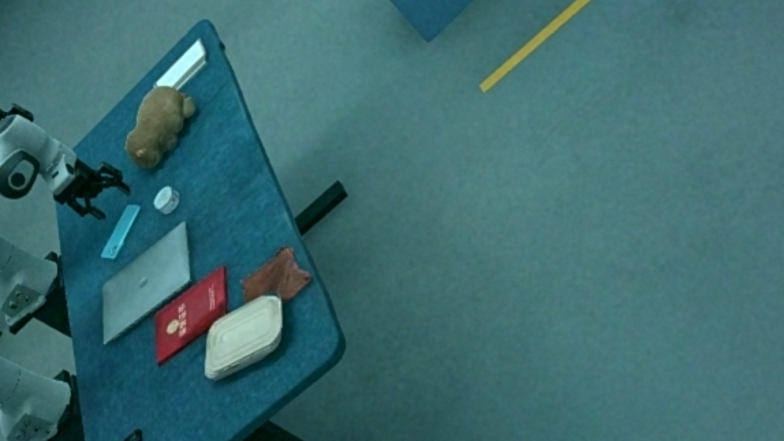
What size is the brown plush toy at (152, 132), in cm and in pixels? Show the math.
True size ≈ 22.9 cm
Opposite edges: (135, 163), (178, 90)
Apparent size = √((178 - 135)² + (163 - 90)²) = 85 px
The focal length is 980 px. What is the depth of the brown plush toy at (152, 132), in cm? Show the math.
Depth = focal length × true size / apparent size = 980 × 22.9 / 85 = 264.0 cm
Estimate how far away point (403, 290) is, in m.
2.93
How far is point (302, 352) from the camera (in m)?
1.96
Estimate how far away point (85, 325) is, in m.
2.58
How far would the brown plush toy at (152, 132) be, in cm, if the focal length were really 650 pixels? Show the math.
Depth = focal length × true size / apparent size = 650 × 22.9 / 85 = 175.1 cm
